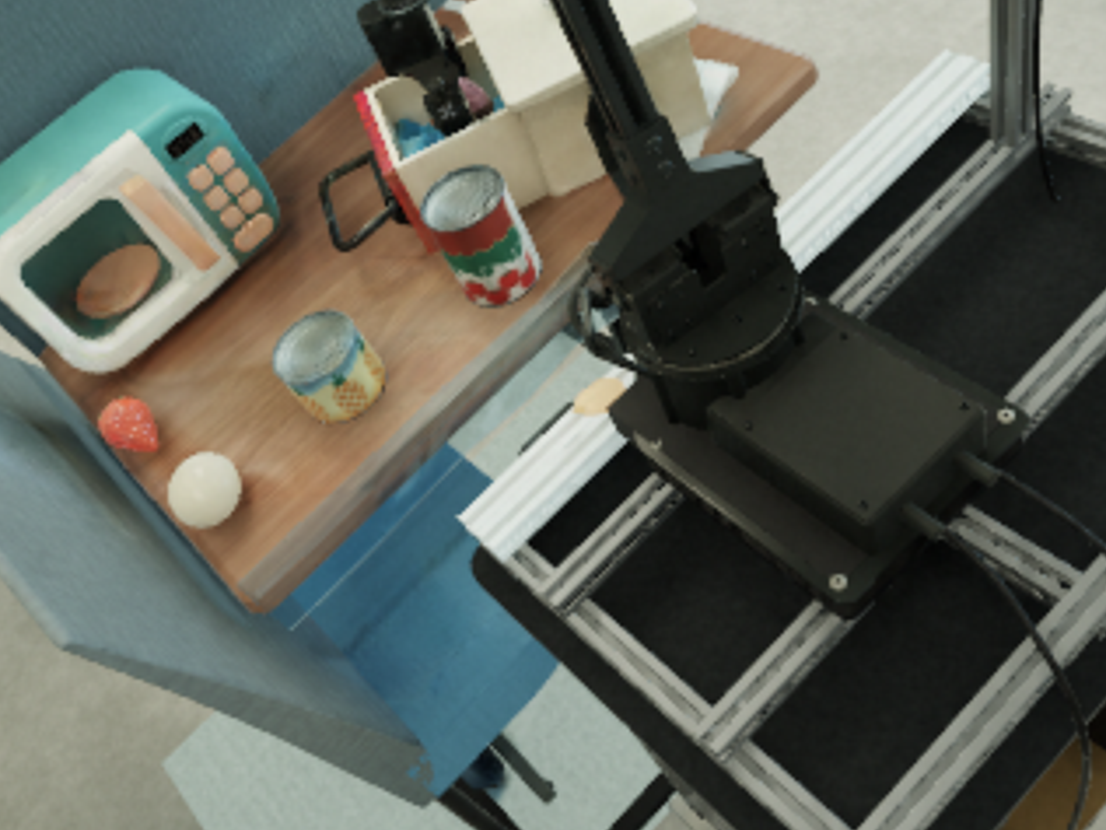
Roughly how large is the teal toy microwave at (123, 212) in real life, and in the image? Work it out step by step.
Physical size ≈ 21.5 cm
Edge pixels: (12, 308), (227, 124)
Size in pixels = √((227 − 12)² + (308 − 124)²) = 283 px
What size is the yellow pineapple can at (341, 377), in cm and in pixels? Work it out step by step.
Physical size ≈ 8.0 cm
Edge pixels: (294, 325), (369, 409)
Size in pixels = √((369 − 294)² + (409 − 325)²) = 113 px
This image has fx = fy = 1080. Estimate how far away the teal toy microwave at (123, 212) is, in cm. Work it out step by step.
Distance = focal length × physical size / size in pixels = 1080 × 21.5 / 283 = 82.0 cm
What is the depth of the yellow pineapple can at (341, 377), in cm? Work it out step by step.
Distance = focal length × physical size / size in pixels = 1080 × 8.0 / 113 = 76.5 cm
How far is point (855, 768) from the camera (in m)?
0.567
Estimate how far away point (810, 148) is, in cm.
171.7
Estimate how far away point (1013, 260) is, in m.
0.709
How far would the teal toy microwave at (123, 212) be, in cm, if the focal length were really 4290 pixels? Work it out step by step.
Distance = focal length × physical size / size in pixels = 4290 × 21.5 / 283 = 325.9 cm
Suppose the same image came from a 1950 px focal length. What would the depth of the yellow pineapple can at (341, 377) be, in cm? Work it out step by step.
Distance = focal length × physical size / size in pixels = 1950 × 8.0 / 113 = 138.1 cm
